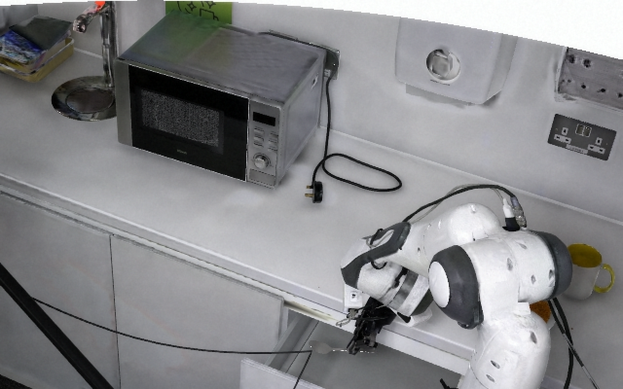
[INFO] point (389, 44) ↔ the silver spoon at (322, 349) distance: 79 centimeters
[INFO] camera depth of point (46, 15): 282 centimeters
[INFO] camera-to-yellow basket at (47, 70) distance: 269 centimeters
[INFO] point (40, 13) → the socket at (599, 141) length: 160 centimeters
